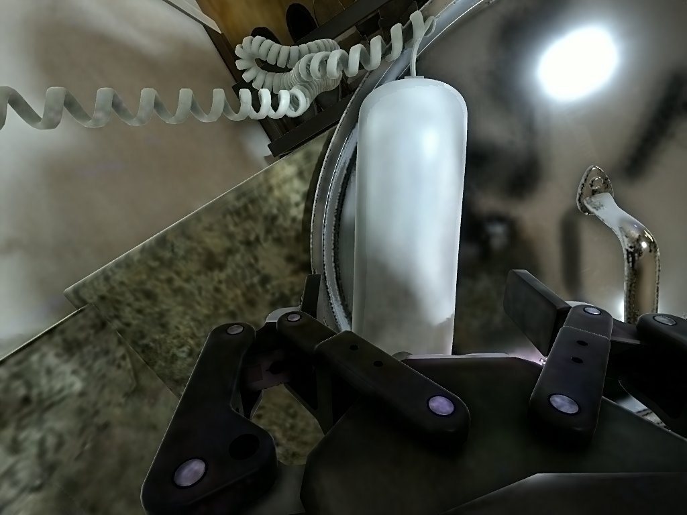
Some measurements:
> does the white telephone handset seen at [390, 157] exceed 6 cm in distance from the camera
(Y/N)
Y
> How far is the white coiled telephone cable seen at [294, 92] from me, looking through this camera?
17.4 cm
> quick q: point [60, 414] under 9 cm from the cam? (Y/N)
N
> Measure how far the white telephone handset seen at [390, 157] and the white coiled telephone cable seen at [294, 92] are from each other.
6.8 cm
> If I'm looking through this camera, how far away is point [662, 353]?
10.2 cm
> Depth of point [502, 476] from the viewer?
6.2 cm
